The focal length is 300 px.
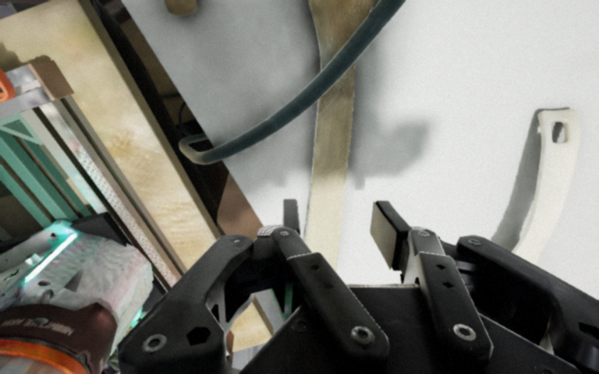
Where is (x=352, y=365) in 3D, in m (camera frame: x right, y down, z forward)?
(0.012, 0.039, 0.065)

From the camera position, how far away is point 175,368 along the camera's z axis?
0.216ft

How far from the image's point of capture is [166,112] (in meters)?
0.449

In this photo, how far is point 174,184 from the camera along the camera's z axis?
1.355 ft

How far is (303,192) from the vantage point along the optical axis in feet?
0.680

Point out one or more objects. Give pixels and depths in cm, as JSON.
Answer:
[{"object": "dark cord", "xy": [326, 82], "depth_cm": 13.4}, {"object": "cream serving spoon", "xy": [543, 210], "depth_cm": 19.8}]

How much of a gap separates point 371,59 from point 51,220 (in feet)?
1.432

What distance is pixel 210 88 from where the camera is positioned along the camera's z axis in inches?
6.72

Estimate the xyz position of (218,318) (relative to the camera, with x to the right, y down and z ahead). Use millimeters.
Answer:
(-26, 42, 95)

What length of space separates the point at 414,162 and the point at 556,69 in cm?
9.5

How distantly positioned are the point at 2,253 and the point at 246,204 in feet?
2.953

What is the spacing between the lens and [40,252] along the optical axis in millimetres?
384

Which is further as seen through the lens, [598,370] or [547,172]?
[547,172]

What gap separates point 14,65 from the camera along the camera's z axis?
0.331 meters

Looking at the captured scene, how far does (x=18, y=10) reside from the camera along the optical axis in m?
0.338

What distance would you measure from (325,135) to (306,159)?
0.079ft

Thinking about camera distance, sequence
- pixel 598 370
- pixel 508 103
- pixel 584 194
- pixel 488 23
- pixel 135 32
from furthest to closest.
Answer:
pixel 135 32
pixel 584 194
pixel 508 103
pixel 488 23
pixel 598 370

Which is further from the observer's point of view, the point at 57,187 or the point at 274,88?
the point at 57,187
